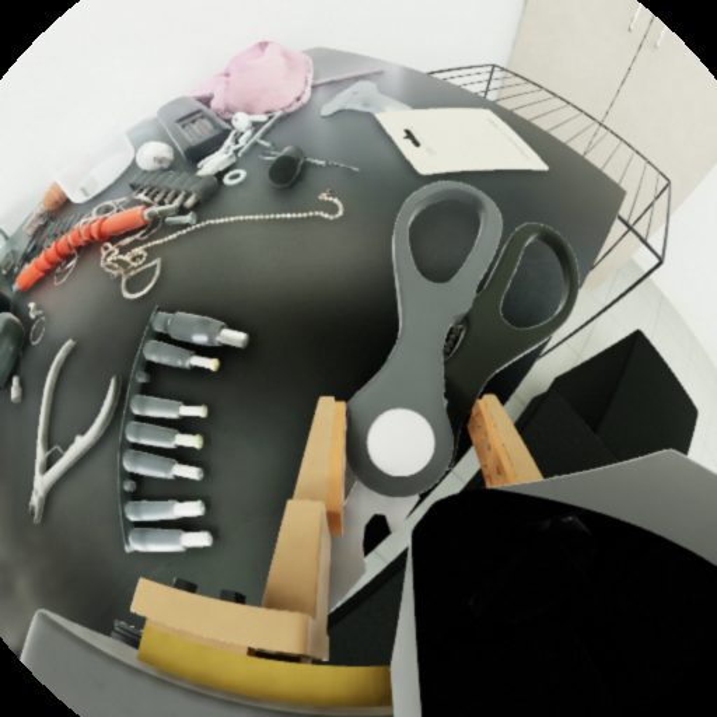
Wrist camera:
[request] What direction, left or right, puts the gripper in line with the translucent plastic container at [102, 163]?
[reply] left
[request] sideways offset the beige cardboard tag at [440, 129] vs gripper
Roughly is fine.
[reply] right 0.05 m
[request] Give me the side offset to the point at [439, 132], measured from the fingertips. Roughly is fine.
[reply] right 0.05 m
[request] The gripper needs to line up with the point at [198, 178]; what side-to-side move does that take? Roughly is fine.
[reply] left 0.12 m
